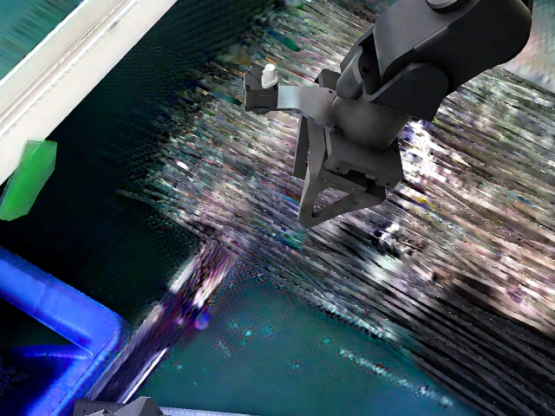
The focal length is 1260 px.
Measured from the camera, the surface at 105,110 is 1.46 meters away.
The estimated depth of the surface at 463,240 from the camera is 1.24 meters.
In the depth comparison of the green tag @ 37,167 and the tie offcuts @ 10,370, the closer one is the green tag.
